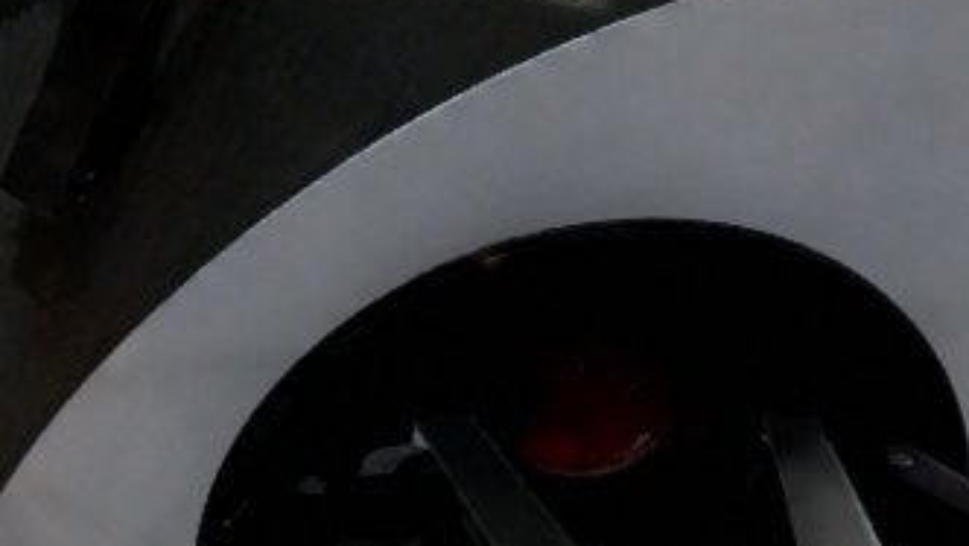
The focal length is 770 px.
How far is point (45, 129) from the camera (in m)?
0.816
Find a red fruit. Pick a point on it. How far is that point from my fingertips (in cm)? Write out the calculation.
Where the fingertips would meet: pixel (569, 413), depth ≈ 16.8 cm
Red fruit: pixel (582, 404), depth ≈ 15.7 cm
Forward = object depth − fingertip depth = 15.7 − 16.8 = -1.1 cm
Right of the fingertips ≈ 0.0 cm
Down from the fingertips ≈ -0.4 cm
Distance = √(forward² + right² + down²) = √((-1.1)² + 0.0² + (-0.4)²) = 1.2 cm
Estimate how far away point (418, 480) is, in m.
0.114
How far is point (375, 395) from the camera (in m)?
0.191
